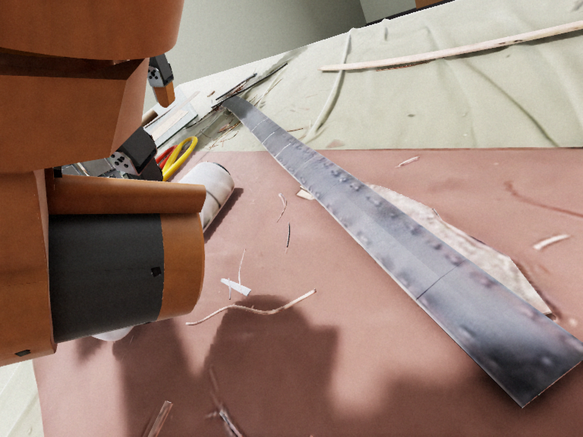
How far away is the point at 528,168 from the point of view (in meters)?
0.140

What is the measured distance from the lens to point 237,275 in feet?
0.654

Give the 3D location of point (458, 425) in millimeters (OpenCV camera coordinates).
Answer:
(57, 71, 96)

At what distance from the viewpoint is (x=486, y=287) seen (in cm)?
10.8

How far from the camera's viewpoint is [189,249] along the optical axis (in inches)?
4.58

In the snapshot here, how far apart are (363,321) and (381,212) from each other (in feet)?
0.194

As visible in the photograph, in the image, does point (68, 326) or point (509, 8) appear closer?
point (68, 326)

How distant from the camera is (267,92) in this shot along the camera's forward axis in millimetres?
419

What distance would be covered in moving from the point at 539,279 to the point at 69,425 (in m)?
0.281

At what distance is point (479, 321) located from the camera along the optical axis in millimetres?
103

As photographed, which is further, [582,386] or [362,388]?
[362,388]

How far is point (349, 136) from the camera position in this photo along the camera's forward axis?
0.241 m

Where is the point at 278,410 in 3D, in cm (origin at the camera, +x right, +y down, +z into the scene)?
(-0.6, 8.8, 12.8)

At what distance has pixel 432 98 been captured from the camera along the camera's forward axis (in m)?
0.217

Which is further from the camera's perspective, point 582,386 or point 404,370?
point 404,370

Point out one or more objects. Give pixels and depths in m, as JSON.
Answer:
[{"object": "scissors", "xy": [168, 170], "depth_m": 0.390}, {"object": "thin light strip", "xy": [439, 53], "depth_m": 0.240}, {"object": "pale blue-grey cutting board", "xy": [188, 117], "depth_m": 0.554}]

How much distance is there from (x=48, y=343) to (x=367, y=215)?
147 millimetres

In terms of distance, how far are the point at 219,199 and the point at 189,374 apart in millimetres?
137
